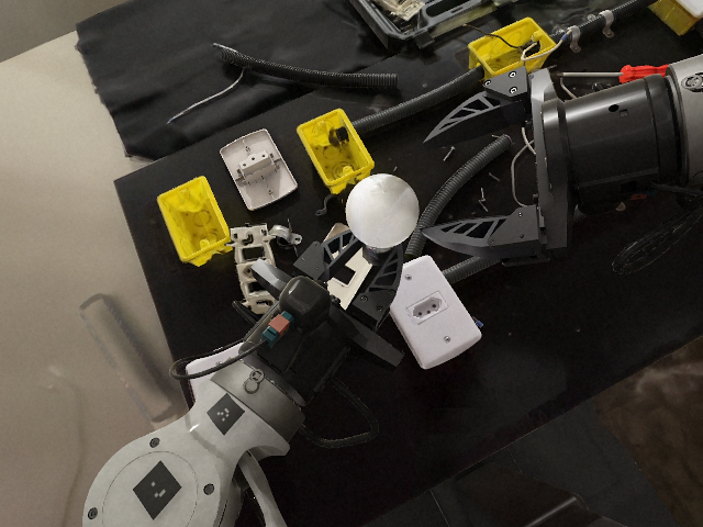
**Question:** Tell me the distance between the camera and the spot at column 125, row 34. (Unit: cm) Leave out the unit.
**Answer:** 76.5

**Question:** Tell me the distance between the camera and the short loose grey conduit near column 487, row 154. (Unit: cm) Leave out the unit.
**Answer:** 57.8

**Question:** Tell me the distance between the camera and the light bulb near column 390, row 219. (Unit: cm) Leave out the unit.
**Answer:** 31.6

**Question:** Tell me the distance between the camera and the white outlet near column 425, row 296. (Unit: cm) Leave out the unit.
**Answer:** 48.2

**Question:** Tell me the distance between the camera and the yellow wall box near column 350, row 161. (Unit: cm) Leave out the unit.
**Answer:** 61.1

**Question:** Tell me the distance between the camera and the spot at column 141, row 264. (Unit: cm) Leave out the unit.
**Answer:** 57.9

